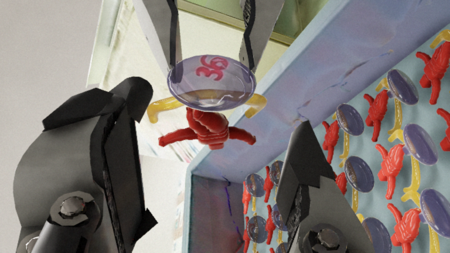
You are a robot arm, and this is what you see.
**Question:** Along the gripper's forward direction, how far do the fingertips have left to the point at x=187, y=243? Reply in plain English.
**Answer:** About 18.4 centimetres along the axis.

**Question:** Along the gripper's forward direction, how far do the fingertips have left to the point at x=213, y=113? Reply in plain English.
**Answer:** About 2.8 centimetres along the axis.

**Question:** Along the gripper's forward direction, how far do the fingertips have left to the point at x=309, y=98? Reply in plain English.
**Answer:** About 23.0 centimetres along the axis.

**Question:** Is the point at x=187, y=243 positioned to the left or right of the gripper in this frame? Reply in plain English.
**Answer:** The answer is left.

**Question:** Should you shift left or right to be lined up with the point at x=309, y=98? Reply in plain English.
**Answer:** The point at x=309, y=98? right.

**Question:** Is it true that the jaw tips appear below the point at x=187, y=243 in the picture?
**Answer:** No.

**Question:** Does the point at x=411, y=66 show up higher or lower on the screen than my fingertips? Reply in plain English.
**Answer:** In the image, the point at x=411, y=66 appears higher than the fingertips.

